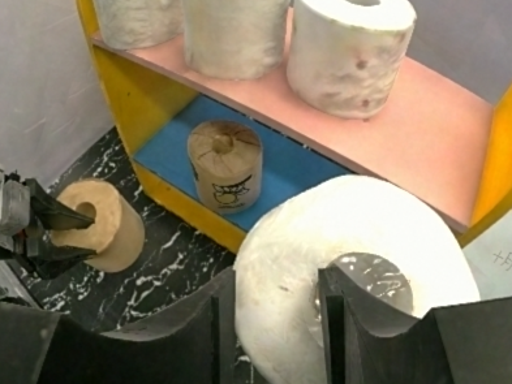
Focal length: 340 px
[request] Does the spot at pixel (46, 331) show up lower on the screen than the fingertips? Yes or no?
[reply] Yes
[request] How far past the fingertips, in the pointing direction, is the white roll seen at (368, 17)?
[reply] Around 18.6 centimeters
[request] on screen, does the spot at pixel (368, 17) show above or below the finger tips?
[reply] Above
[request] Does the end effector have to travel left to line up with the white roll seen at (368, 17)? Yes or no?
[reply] No
